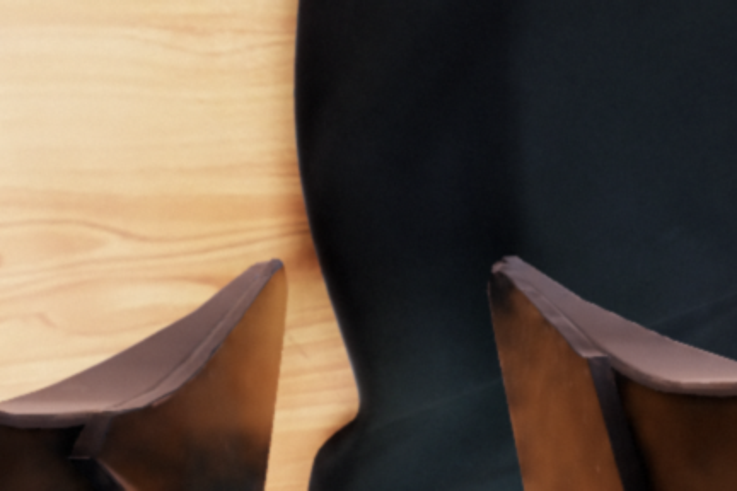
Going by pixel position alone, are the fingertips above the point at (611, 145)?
no

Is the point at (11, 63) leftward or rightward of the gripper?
left

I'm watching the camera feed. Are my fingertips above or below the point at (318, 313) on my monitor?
above

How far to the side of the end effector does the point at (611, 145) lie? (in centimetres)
5.6 centimeters to the right

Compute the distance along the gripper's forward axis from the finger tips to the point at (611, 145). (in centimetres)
about 2.4 centimeters

